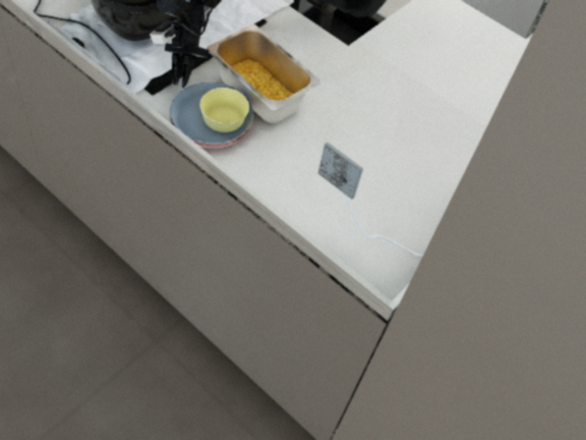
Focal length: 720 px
In this image, is the silver metal tray located at <289, 72> over 9.8 ft away from the camera?
Answer:
No
How far does pixel <251, 421> lie from the point of view of this shot, in feet? A rough figure will do. Use a full sentence.
Answer:
The estimated depth of pixel <251, 421> from the camera is 7 ft.
How far does pixel <166, 59> lie from the point of view of this shot, in feet? A rough figure will do. Tell me briefly.
Answer:
Pixel <166, 59> is at a depth of 6 ft.
Tell me the distance from the viewpoint to pixel <272, 111>. [feet] A rough figure will do. Tell me briefly.
Answer:
In camera coordinates, pixel <272, 111> has a depth of 6 ft.
What depth would a depth sensor at the camera report for pixel <221, 421>, in feet? A rough figure will do. Tell me briefly.
Answer:
The depth at pixel <221, 421> is 7 ft.
For this image, determine the depth of pixel <206, 305>. [feet] A rough figure will do. Tell me briefly.
Answer:
Pixel <206, 305> is at a depth of 7 ft.
need distance the silver metal tray located at <289, 72> to pixel <397, 437>
[feet] A rough figure will do. Use a full sentence.
Answer:
distance from the silver metal tray located at <289, 72> to pixel <397, 437> is roughly 3 ft
